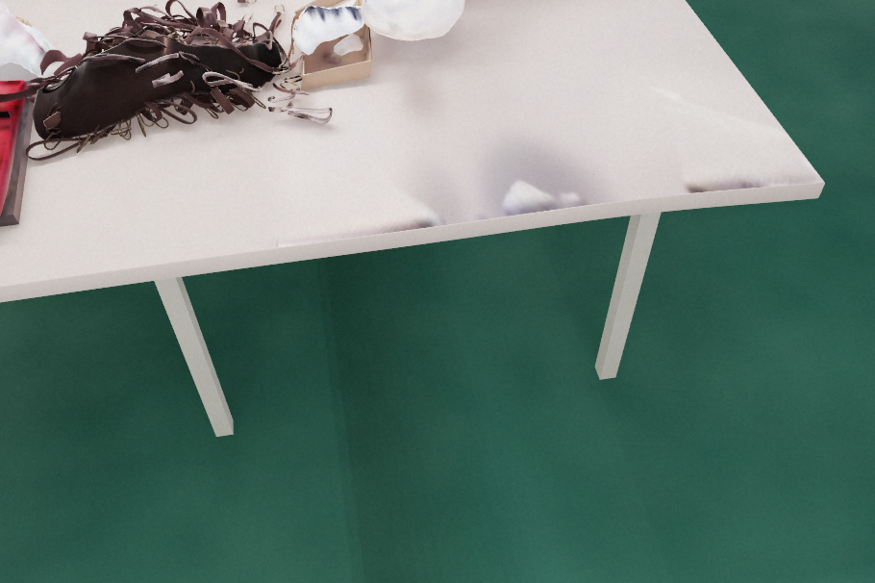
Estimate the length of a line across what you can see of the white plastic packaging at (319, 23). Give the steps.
Real span ~ 15.4 cm
Edge pixels: (293, 38), (356, 5)
Span in pixels = sqrt((356 - 293)**2 + (38 - 5)**2) = 71 px
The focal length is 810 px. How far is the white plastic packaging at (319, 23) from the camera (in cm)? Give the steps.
Distance = focal length * real span / span in pixels = 810 * 15.4 / 71 = 175.7 cm
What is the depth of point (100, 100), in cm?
160.4
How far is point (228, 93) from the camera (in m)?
1.674
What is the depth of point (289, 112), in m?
1.668
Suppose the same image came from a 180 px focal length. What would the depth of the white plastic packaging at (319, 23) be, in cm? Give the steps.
Distance = focal length * real span / span in pixels = 180 * 15.4 / 71 = 39.0 cm
